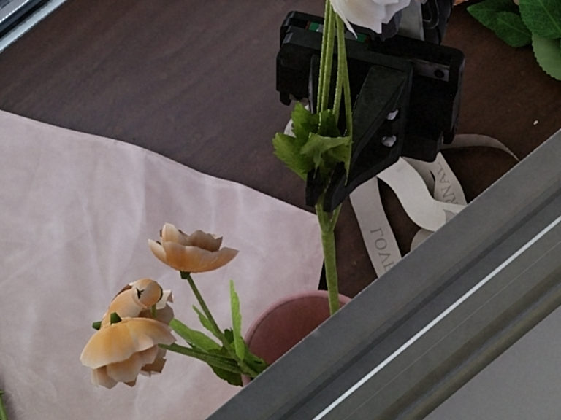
Operator: Along the viewing direction, how far away is the white poppy spray seen at (310,137)? Reply in plain English.
Robot: That's 112.9cm.
Operator: Which lies at the greater depth: the spot at (407,294) or the peach poppy spray seen at (139,347)? Reply in plain English.
Robot: The peach poppy spray seen at (139,347) is further away.
Operator: How far does the camera sit from the spot at (502,9)? Reply in plain English.
Robot: Roughly 169.8cm from the viewpoint.
